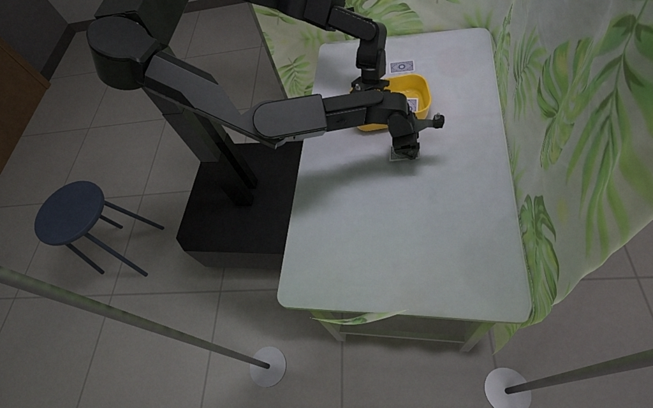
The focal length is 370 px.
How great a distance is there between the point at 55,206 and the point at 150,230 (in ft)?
1.607

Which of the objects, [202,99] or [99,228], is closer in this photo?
[202,99]

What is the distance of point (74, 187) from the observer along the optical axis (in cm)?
168.9

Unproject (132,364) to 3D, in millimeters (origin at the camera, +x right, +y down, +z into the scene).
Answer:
(-896, 740, 1708)

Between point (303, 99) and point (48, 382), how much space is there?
6.189ft

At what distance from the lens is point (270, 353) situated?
63.11 inches

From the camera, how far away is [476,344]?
1481 mm

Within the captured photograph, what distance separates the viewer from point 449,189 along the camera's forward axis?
1.015 m

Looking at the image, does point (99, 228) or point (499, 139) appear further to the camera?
point (99, 228)

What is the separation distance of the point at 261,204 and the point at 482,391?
117.9 centimetres

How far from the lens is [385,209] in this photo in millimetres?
1022

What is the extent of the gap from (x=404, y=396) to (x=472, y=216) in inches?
34.03

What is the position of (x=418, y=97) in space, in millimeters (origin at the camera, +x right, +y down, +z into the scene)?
(295, -342, 1191)

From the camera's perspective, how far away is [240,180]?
1.603 m

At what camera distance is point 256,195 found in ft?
5.718

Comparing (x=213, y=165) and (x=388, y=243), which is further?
(x=213, y=165)

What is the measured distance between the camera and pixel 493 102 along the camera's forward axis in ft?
3.709
